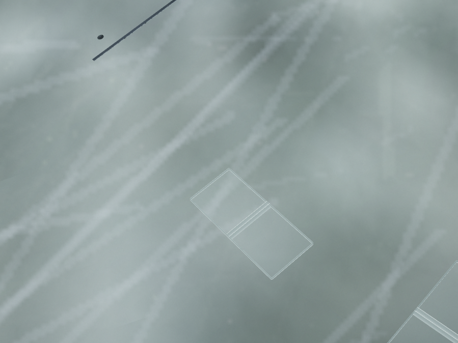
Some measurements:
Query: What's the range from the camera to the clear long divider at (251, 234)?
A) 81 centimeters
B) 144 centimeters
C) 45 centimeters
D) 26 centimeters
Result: C)
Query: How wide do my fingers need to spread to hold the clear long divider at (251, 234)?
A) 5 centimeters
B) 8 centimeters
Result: A)
